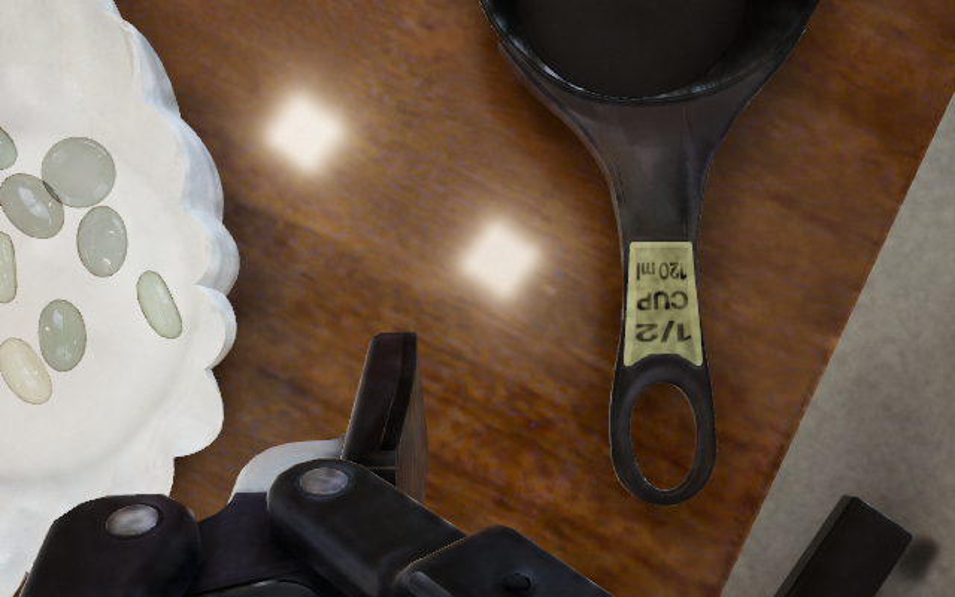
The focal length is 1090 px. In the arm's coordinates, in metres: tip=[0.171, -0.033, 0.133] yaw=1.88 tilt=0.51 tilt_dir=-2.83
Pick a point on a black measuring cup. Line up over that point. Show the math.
Black measuring cup: at (672, 114)
Spot straight below the gripper: (651, 364)
Offset right in the picture ≈ 0.006 m
Offset up in the picture ≈ 0.055 m
Picture right, in the arm's axes = (cos(yaw), sin(yaw)) = (cos(1.88), sin(1.88)) = (-0.304, 0.953)
Picture up, in the arm's axes = (-sin(yaw), cos(yaw)) = (-0.953, -0.304)
Move = offset right × picture right + offset up × picture up = 0.006 × (-0.304, 0.953) + 0.055 × (-0.953, -0.304) = (-0.054, -0.011) m
New position = tip + move = (0.171, -0.033) + (-0.054, -0.011) = (0.117, -0.044) m
Length of the move = √((-0.054)² + (-0.011)²) = 0.055 m
Lined up before the move (within 0.02 m)? 0.055 ≥ 0.02, so no
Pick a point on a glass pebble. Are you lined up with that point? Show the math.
Glass pebble: at (21, 208)
Spot straight below the gripper: (651, 364)
Offset right in the picture ≈ -0.147 m
Offset up in the picture ≈ 0.041 m
Picture right, in the arm's axes = (cos(yaw), sin(yaw)) = (cos(1.88), sin(1.88)) = (-0.304, 0.953)
Picture up, in the arm's axes = (-sin(yaw), cos(yaw)) = (-0.953, -0.304)
Move = offset right × picture right + offset up × picture up = -0.147 × (-0.304, 0.953) + 0.041 × (-0.953, -0.304) = (0.006, -0.153) m
New position = tip + move = (0.171, -0.033) + (0.006, -0.153) = (0.177, -0.186) m
Length of the move = √(0.006² + (-0.153)²) = 0.153 m
Lined up (within 0.02 m)? 0.153 ≥ 0.02, so no
